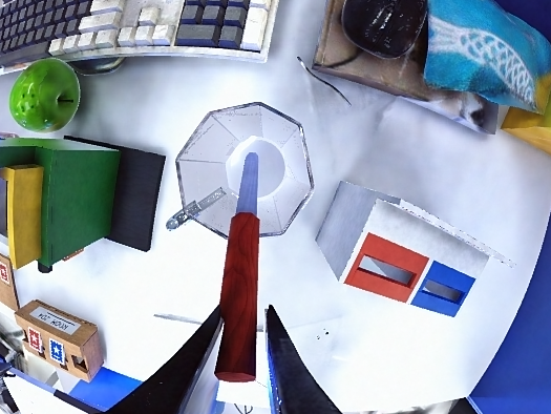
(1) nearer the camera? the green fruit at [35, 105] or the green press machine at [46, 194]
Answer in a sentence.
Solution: Of the green fruit at [35, 105] and the green press machine at [46, 194], the shallower in depth is the green press machine.
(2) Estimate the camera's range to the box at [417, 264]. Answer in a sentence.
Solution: The range from the camera to the box at [417, 264] is 6.6 inches.
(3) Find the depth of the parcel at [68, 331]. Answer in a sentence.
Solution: The parcel at [68, 331] sits 9.5 inches from the camera.
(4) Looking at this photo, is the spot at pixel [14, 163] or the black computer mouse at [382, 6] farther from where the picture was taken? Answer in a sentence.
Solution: Checking the spot at pixel [14, 163] against the black computer mouse at [382, 6], the farther from the camera turns out to be the black computer mouse at [382, 6].
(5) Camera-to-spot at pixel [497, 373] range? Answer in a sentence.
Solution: In camera coordinates, the spot at pixel [497, 373] has a depth of 11.2 inches.
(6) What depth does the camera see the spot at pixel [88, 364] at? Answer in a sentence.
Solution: The z-distance from the camera to the spot at pixel [88, 364] is 9.5 inches.
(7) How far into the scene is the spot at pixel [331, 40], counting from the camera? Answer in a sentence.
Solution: Measured from the camera, the spot at pixel [331, 40] is 8.0 inches away.
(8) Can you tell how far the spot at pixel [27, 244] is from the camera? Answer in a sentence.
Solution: The z-distance from the camera to the spot at pixel [27, 244] is 5.1 inches.
